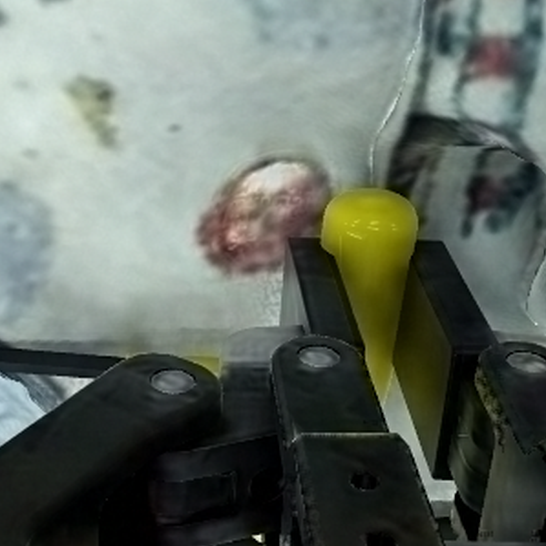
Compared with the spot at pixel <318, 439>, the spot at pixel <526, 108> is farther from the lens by 4.4 centimetres.
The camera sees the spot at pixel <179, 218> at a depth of 16.7 centimetres.
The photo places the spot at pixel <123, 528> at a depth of 13.1 centimetres.
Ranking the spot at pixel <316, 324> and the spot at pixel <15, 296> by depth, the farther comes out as the spot at pixel <15, 296>.
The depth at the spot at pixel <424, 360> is 15.3 centimetres.
